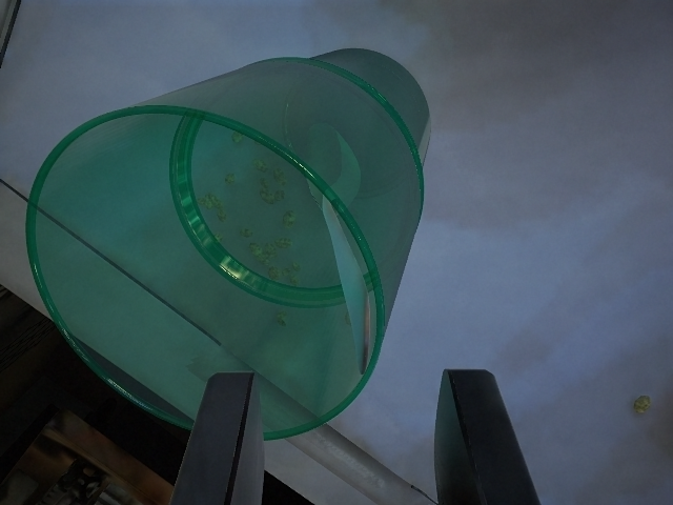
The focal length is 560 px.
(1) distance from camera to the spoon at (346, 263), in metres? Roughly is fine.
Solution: About 0.13 metres.
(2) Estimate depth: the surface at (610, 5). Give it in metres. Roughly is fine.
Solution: About 0.19 metres.
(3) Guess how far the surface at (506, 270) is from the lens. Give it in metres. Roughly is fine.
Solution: About 0.25 metres.
